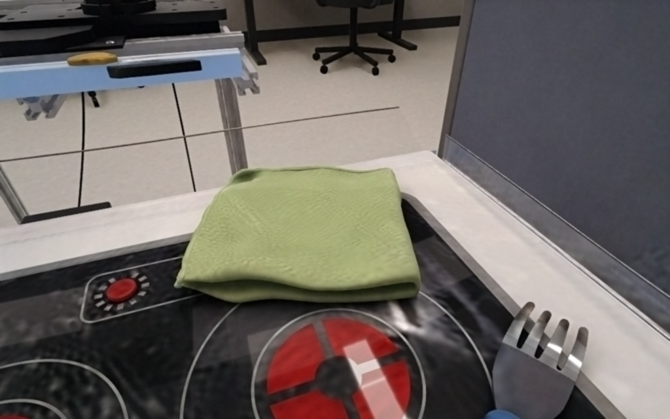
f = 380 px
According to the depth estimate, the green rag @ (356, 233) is 18 cm from the camera.
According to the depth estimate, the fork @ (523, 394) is 13 cm from the camera.
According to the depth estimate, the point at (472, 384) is 13 cm from the camera.
